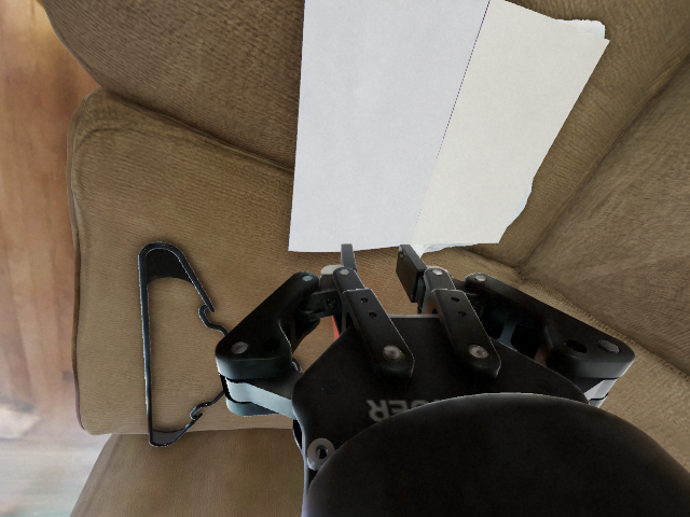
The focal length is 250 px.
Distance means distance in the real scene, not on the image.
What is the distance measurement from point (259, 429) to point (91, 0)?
2.225 feet

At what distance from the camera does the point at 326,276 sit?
133 mm

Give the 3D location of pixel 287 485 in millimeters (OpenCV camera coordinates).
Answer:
(-119, 462, 513)

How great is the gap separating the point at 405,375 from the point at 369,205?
0.21 m

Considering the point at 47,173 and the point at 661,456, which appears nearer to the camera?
the point at 661,456

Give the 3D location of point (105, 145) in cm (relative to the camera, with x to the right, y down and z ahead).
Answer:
(-21.6, -10.2, 21.5)

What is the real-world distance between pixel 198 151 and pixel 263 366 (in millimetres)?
244

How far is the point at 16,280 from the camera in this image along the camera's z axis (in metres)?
0.71

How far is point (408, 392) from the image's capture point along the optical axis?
2.79 inches

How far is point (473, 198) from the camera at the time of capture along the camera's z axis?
0.32 m

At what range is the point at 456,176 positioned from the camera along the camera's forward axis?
29.1cm

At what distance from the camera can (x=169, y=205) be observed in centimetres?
24.5

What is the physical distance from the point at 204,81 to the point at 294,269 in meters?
0.21

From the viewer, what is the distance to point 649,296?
12.55 inches

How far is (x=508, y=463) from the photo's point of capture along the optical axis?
0.03 metres

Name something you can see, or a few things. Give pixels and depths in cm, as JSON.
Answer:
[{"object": "black clothes hanger", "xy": [153, 254], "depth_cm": 25.9}, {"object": "book", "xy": [460, 77], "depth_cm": 23.3}]

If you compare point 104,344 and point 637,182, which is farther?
point 637,182

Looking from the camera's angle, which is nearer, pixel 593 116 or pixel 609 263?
pixel 593 116
